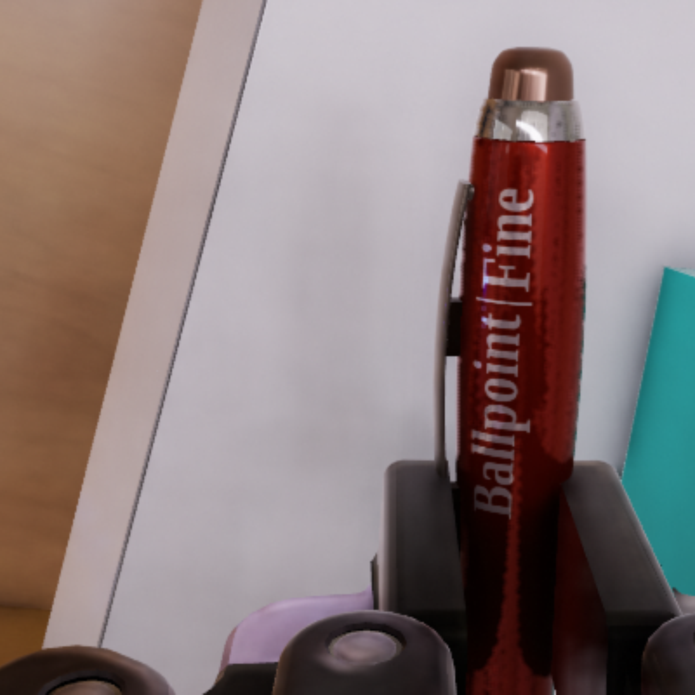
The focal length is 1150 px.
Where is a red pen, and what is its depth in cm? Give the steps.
Location: (532, 270)
Opposite edges: (432, 366), (582, 375)
Apparent size = √((582 − 432)² + (375 − 366)²) = 150 px
True size ≈ 1.5 cm
Distance = focal length × true size ÷ apparent size = 1150 × 1.5 ÷ 150 = 11.5 cm
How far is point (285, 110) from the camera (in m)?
0.149
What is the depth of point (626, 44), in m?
0.165
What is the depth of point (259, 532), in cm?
16.3
